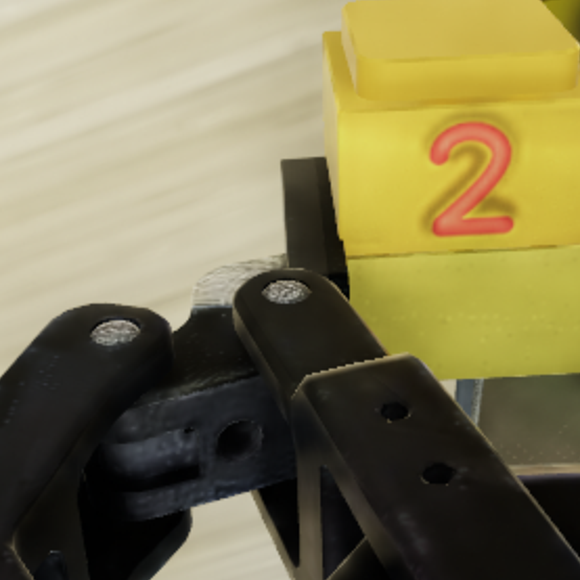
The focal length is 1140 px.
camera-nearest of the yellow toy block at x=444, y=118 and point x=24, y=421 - Point x=24, y=421.
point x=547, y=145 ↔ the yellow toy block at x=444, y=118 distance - 13 millimetres.
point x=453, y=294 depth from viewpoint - 143 millimetres.
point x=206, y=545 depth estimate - 401 millimetres.
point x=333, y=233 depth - 140 millimetres.
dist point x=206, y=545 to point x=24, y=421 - 306 millimetres.
